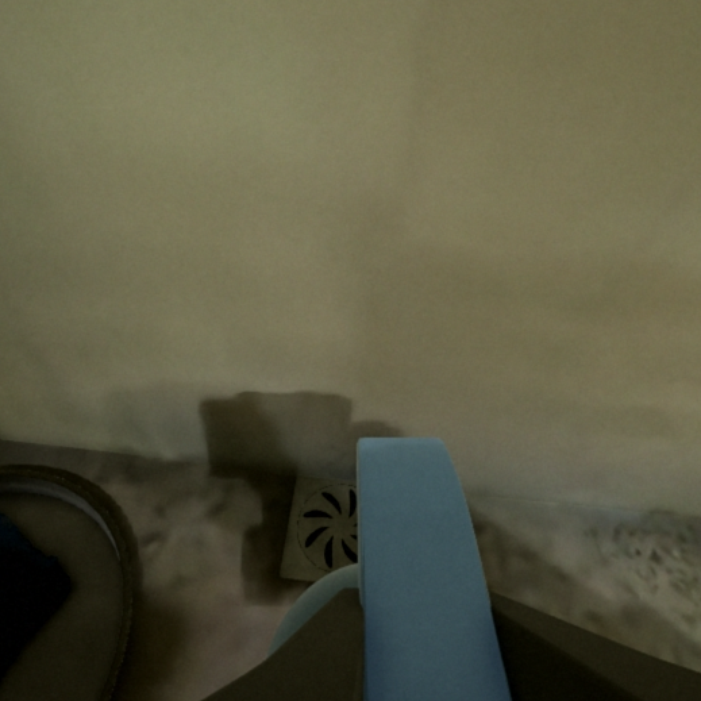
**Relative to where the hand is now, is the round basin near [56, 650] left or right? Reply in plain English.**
Left.

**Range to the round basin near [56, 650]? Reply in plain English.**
It's roughly 347 millimeters from the lens.

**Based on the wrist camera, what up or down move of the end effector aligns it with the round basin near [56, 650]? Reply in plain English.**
You need 199 millimeters down.

